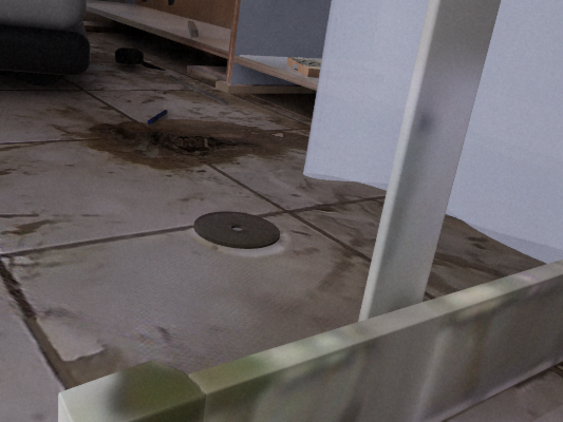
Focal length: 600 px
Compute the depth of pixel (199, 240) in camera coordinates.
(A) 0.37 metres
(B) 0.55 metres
(B)
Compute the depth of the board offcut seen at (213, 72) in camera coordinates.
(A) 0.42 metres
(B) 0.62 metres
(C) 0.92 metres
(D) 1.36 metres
(D)
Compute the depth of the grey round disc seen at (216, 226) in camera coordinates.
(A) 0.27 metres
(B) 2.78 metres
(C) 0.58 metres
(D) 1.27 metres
(C)
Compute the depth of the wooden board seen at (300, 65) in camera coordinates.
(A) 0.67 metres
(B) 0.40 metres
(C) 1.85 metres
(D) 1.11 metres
(D)
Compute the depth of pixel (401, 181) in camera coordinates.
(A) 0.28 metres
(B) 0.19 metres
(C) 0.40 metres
(A)
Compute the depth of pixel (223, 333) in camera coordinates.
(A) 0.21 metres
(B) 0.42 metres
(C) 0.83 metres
(B)
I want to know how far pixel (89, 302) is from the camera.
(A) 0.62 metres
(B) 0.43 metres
(B)
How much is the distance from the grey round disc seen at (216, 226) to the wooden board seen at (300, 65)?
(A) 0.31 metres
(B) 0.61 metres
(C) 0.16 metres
(B)
